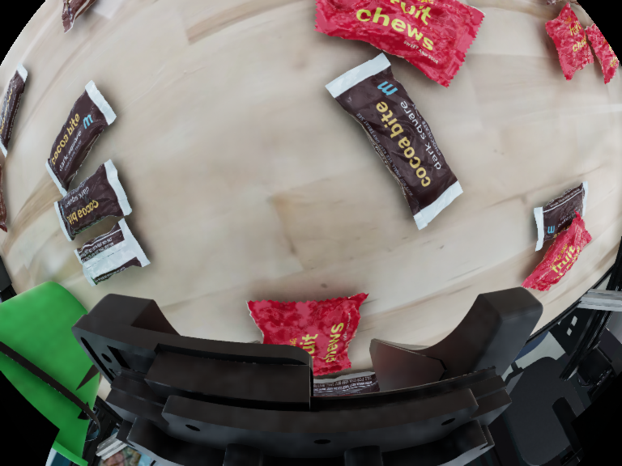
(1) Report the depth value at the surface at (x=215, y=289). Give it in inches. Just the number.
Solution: 5.4
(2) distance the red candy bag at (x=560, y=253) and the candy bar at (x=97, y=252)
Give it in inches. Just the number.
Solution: 12.9
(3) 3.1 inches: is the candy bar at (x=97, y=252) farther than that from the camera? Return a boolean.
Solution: true
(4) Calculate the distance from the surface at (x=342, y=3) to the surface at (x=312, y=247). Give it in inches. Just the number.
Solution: 4.8
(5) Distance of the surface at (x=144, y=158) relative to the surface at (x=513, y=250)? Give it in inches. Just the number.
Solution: 9.6
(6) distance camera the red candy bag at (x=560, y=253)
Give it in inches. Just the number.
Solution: 4.5
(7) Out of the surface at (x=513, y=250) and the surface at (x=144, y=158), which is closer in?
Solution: surface at (x=144, y=158)
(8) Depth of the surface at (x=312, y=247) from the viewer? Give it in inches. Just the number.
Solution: 5.0
